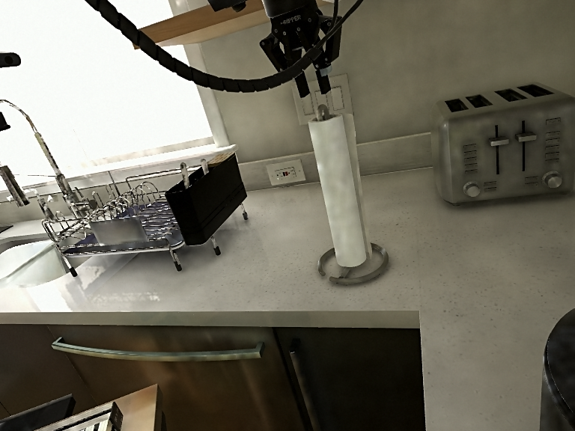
- closer one? the dish rack located at column 201, row 221 / the kitchen paper holder located at column 337, row 280
- I'd say the kitchen paper holder.
- closer one? the spot at pixel column 467, row 107 / the spot at pixel column 402, row 126
- I'd say the spot at pixel column 467, row 107.
- closer one? the toaster located at column 467, row 153 / the spot at pixel column 90, row 254
- I'd say the toaster located at column 467, row 153.
- closer one? the spot at pixel column 537, row 8 / the spot at pixel column 350, row 200
- I'd say the spot at pixel column 350, row 200.
- What distance separates the spot at pixel column 435, row 35 from the camera? [inches]
- 37.4 in.
- Please tell me the depth of the spot at pixel column 217, row 239 as seen from the camera. [inches]
- Depth: 39.0 in.
